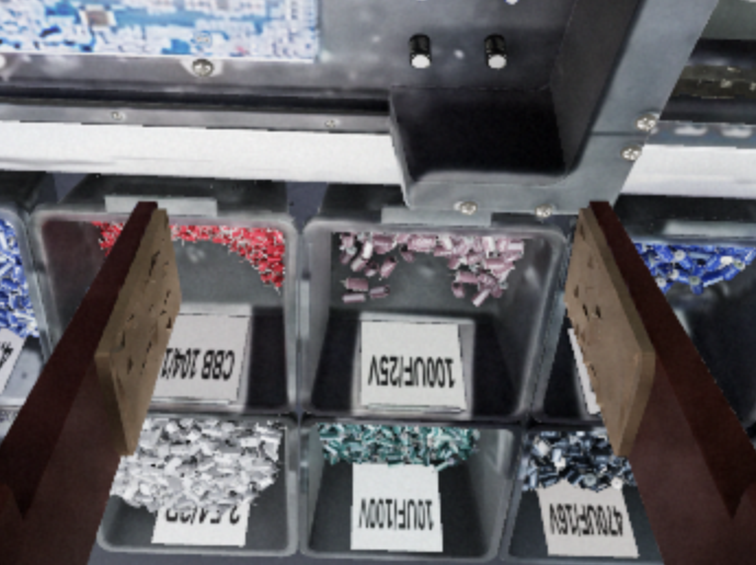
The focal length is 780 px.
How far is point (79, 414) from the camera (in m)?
0.105
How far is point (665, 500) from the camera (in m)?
0.108
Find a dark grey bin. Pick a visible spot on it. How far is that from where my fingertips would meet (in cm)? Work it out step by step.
Where the fingertips would meet: pixel (372, 254), depth ≈ 14.9 cm
Dark grey bin: pixel (356, 522), depth ≈ 48.1 cm
Forward = object depth − fingertip depth = 48.1 − 14.9 = 33.2 cm
Right of the fingertips ≈ -0.7 cm
Down from the fingertips ≈ 19.2 cm
Total distance = √(forward² + right² + down²) = √(33.2² + (-0.7)² + 19.2²) = 38.4 cm
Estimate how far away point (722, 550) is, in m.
0.090
